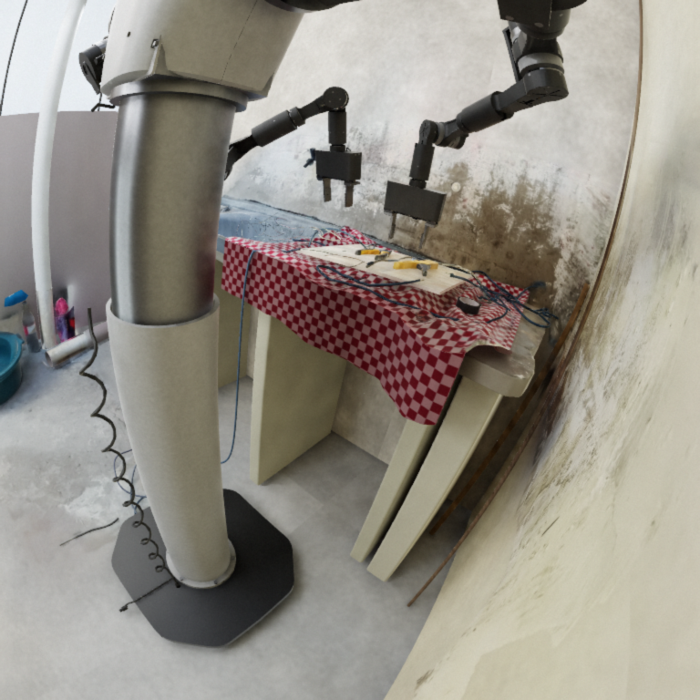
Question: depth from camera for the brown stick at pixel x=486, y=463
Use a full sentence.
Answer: The camera sees the brown stick at pixel x=486, y=463 at a depth of 100.3cm.

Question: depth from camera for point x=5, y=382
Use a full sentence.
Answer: The camera sees point x=5, y=382 at a depth of 104.4cm.

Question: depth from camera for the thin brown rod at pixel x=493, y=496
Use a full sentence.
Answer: The camera sees the thin brown rod at pixel x=493, y=496 at a depth of 72.7cm.

